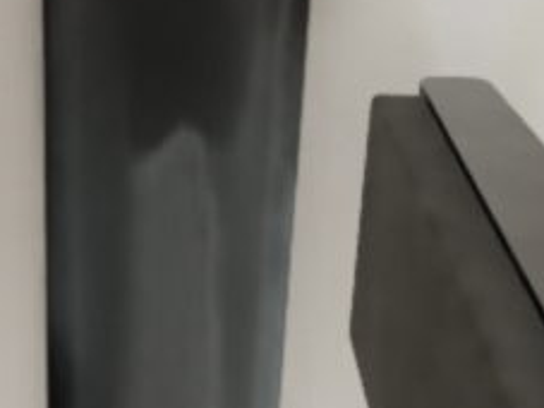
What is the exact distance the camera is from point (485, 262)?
0.064 m

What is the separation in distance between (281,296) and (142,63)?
2.4 cm

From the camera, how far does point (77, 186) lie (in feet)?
0.366

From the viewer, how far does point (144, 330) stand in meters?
0.118

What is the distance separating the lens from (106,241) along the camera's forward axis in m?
0.114

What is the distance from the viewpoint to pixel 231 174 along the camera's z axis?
0.112 metres

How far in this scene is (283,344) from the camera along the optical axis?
4.73 inches

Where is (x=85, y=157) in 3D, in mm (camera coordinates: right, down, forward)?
(-15, -4, 111)

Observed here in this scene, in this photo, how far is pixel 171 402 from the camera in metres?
0.121

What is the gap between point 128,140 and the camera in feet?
0.362

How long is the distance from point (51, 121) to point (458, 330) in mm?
57

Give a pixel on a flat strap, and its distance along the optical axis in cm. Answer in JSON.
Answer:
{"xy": [135, 171], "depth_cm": 11.2}

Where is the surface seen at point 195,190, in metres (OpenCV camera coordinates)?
(-0.006, -0.001, 0.113)
